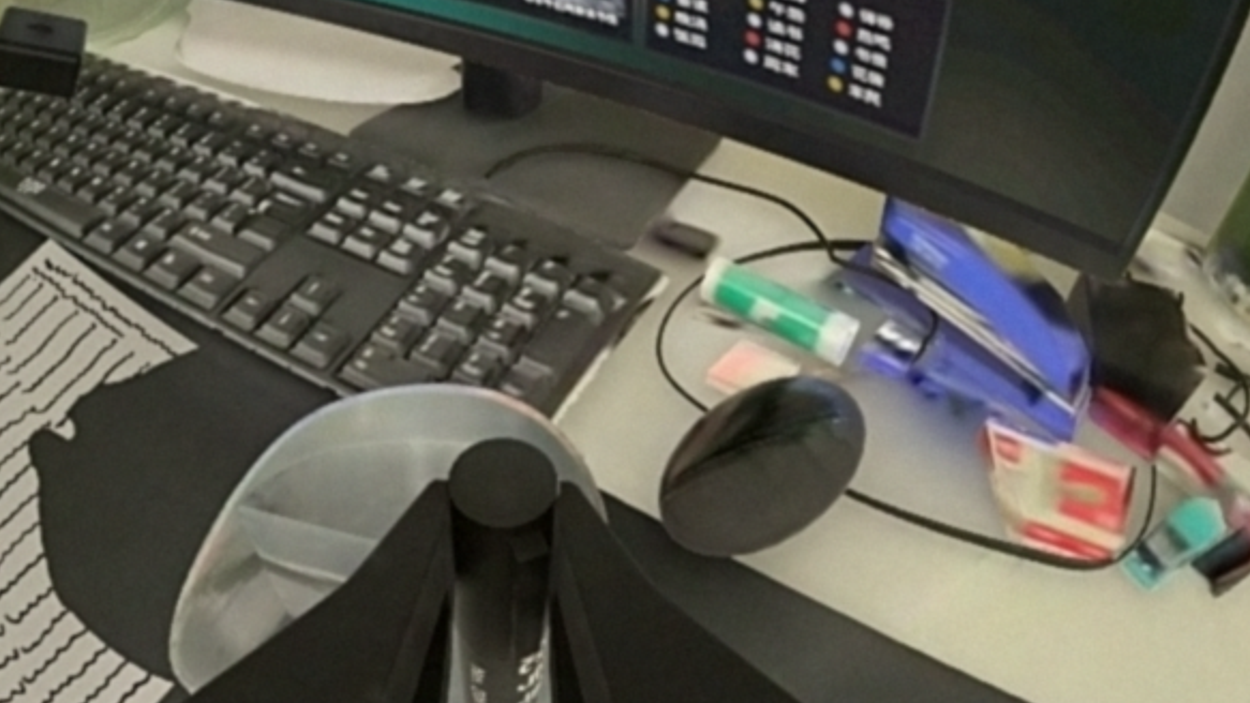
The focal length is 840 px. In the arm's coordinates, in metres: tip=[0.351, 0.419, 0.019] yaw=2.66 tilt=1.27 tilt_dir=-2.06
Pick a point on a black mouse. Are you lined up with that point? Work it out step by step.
Black mouse: pixel (783, 485)
Where the gripper would land if it went straight down: (502, 538)
Offset right in the image ≈ 0.091 m
Offset up in the image ≈ 0.083 m
Image right, in the arm's axes = (cos(yaw), sin(yaw)) = (cos(2.66), sin(2.66)) = (-0.886, 0.463)
Image up, in the arm's axes = (-sin(yaw), cos(yaw)) = (-0.463, -0.886)
Move = offset right × image right + offset up × image up = 0.091 × (-0.886, 0.463) + 0.083 × (-0.463, -0.886) = (-0.119, -0.031) m
Target = tip + move = (0.351, 0.419) + (-0.119, -0.031) = (0.232, 0.388) m
Distance to move = √((-0.119)² + (-0.031)²) = 0.123 m
Lined up (within 0.02 m)? 0.123 ≥ 0.02, so no
